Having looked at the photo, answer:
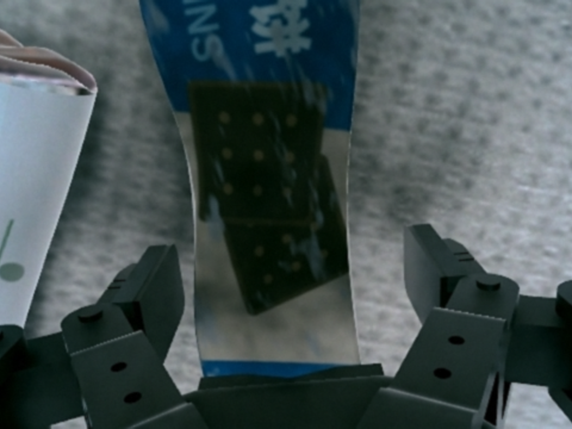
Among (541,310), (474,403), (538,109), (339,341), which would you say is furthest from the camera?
(538,109)

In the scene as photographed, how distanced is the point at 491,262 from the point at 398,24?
0.292ft

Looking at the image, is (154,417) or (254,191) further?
(254,191)

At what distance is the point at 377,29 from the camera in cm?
15.8

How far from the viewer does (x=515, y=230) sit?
180mm

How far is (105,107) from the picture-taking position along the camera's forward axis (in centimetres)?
16.4

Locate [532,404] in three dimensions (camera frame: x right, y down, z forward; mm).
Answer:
(98, 76, 204)

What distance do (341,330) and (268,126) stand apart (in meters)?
0.058

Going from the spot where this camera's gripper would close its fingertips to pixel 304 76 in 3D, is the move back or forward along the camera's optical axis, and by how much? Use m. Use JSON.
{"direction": "back", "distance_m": 0.040}

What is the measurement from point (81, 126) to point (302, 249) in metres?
0.064

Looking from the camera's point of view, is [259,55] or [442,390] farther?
[259,55]

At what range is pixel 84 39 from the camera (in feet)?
0.515

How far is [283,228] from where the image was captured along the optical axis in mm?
126

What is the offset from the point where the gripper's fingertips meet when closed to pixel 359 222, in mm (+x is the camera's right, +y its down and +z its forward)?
(23, -12, 24)

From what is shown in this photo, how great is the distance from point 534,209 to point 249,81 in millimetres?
117

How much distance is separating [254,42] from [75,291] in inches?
4.57

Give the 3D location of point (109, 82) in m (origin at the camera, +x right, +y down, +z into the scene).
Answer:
(-0.055, -0.041, 0.161)

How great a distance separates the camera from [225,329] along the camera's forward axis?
137 mm

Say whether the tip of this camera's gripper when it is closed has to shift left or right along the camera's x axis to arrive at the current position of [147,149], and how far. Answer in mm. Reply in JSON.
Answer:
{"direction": "left", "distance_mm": 47}

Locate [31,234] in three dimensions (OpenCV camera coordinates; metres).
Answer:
(-0.064, 0.005, 0.133)

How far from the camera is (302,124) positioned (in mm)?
116

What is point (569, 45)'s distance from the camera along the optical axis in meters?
0.160

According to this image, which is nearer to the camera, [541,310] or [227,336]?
[541,310]

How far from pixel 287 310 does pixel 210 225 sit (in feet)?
0.101

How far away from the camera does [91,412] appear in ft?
0.237

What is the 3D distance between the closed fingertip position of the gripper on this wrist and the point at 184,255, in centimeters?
4.5

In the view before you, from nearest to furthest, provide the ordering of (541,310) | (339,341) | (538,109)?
(541,310), (339,341), (538,109)
